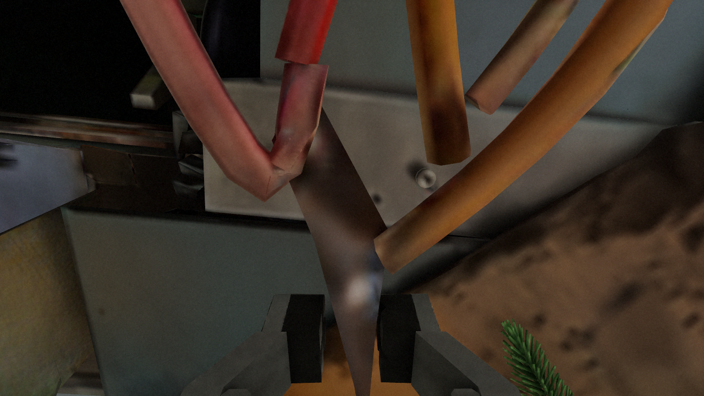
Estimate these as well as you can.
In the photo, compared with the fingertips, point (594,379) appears lower.
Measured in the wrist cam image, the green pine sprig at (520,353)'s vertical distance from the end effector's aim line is 68 mm down.
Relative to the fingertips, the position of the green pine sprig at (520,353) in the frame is lower.
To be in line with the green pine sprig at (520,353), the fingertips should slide 87 mm to the right.
